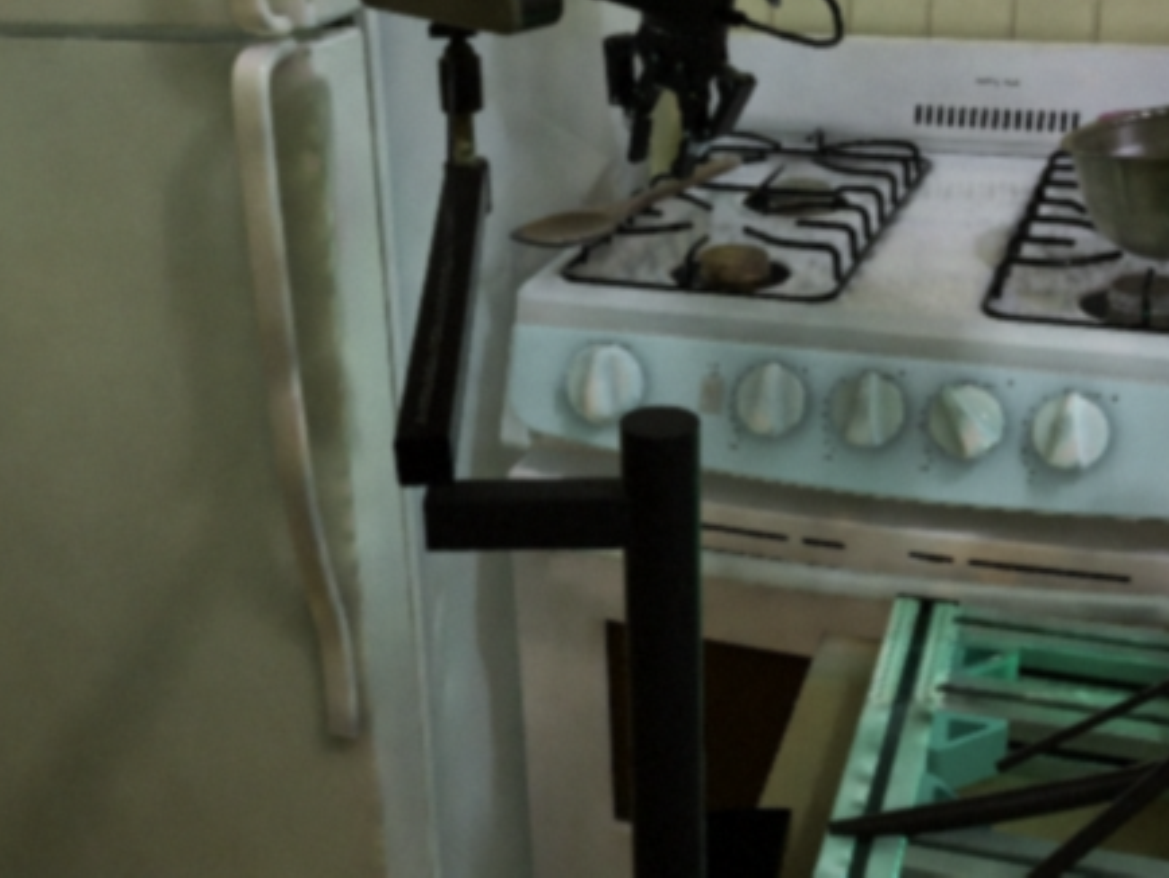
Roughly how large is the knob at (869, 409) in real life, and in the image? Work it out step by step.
Physical span ≈ 5.2 cm
Edges: (843, 436), (894, 385)
Span in the image = √((894 − 843)² + (436 − 385)²) = 72 px
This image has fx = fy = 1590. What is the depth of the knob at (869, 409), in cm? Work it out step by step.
Distance = focal length × physical span ÷ span in the image = 1590 × 5.2 ÷ 72 = 114.8 cm
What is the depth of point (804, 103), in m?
1.655
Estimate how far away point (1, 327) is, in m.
1.172
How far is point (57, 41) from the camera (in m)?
1.067
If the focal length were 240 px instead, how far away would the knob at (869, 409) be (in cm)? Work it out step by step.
Distance = focal length × physical span ÷ span in the image = 240 × 5.2 ÷ 72 = 17.3 cm
